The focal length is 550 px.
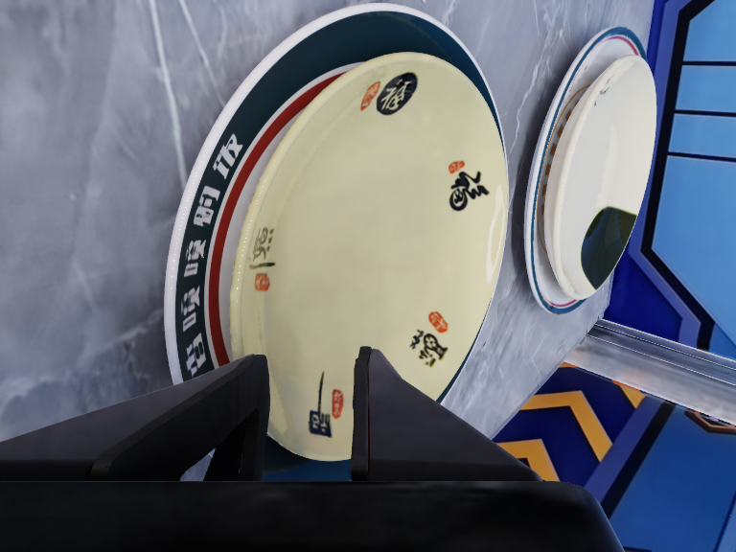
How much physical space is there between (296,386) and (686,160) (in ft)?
1.382

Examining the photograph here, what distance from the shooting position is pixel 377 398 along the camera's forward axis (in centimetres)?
8.5

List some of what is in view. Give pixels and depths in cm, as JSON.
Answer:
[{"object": "cream plate", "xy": [590, 187], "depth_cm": 36.6}]

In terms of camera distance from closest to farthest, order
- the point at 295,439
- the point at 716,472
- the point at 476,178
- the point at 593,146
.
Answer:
the point at 295,439 → the point at 476,178 → the point at 593,146 → the point at 716,472

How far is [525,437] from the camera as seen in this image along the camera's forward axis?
0.479 meters

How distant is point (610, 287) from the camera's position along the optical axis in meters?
0.534

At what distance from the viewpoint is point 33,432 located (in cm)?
6.8

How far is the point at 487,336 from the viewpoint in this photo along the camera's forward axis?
13.23 inches

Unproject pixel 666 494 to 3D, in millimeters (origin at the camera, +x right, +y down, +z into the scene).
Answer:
(226, 165, 417)

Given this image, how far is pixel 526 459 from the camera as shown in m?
0.457

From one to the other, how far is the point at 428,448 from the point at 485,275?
207mm

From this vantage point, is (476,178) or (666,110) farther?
(666,110)

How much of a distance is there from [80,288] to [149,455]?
9.5cm

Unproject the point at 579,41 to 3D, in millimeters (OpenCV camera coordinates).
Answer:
(126, -139, 326)

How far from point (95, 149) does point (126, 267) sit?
33mm

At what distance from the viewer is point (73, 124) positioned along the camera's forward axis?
0.439 feet

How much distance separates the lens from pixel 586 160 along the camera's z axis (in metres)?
0.349

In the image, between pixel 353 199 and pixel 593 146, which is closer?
pixel 353 199
